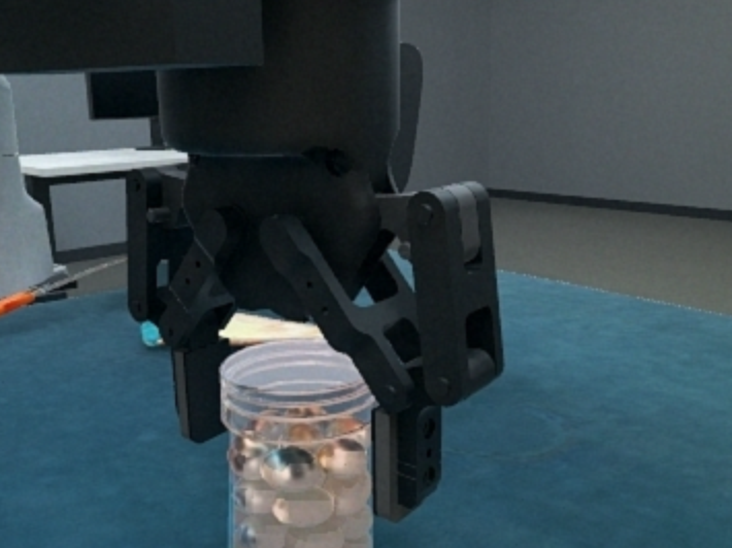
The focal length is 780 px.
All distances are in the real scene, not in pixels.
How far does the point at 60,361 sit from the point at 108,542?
27.4 centimetres

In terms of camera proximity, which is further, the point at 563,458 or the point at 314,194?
the point at 563,458

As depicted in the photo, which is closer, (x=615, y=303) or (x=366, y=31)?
(x=366, y=31)

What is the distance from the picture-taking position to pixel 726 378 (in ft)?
1.752

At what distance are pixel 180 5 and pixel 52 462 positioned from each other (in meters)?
0.338

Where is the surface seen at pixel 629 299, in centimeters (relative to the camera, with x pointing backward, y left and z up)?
(-73.6, -24.7, -2.4)

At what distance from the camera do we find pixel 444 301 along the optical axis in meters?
0.207

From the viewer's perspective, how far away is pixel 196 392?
0.949 ft

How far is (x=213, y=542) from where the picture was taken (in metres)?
0.343

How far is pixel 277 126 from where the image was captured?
21.0 centimetres

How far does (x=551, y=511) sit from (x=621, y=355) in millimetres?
244

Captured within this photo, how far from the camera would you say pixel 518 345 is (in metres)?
0.609

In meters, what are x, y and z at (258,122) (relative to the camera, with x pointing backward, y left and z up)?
(-0.209, 0.029, 0.041)

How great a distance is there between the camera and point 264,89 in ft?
0.679

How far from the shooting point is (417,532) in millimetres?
350

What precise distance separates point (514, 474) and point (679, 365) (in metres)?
0.218

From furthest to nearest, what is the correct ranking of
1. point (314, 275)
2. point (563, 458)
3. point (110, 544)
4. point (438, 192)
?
point (563, 458) → point (110, 544) → point (314, 275) → point (438, 192)
